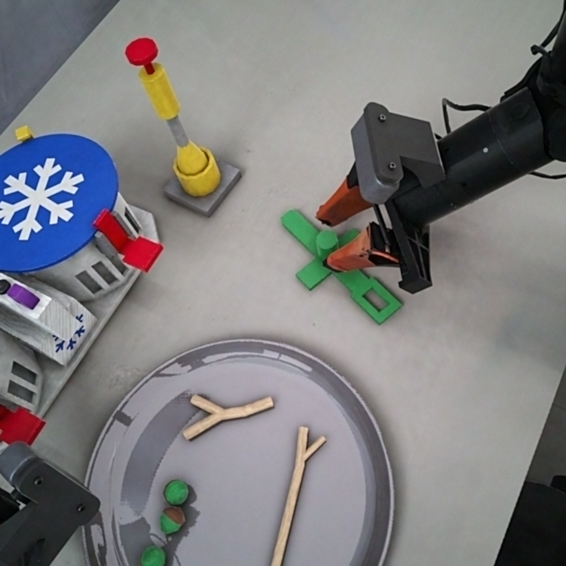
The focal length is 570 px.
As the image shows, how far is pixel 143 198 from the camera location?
2.074 ft

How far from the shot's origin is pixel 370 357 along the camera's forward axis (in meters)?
0.510

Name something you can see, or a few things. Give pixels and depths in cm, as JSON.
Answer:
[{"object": "long twig", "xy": [280, 549], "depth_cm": 44.1}, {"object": "forked twig", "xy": [221, 414], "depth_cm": 49.6}, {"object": "holder", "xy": [218, 173], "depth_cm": 60.8}, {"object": "acorn", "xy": [171, 490], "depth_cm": 46.2}]

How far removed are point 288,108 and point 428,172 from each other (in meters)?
0.286

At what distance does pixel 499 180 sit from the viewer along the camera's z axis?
42.1 cm

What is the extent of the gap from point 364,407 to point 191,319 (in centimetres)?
19.1

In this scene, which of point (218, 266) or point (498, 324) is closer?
point (498, 324)

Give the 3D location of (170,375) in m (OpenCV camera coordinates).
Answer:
(-0.103, 0.085, 0.521)

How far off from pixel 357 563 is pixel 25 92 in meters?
0.744

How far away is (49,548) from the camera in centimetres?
35.7

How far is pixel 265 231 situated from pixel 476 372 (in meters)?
0.247

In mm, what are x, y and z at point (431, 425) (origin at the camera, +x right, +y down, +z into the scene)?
(125, 120, 475)

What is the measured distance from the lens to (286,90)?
2.209 ft

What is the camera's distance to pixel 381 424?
48.2 centimetres

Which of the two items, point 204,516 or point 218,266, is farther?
point 218,266

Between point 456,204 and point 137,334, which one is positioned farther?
point 137,334

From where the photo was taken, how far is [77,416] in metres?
0.527

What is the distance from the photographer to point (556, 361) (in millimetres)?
484
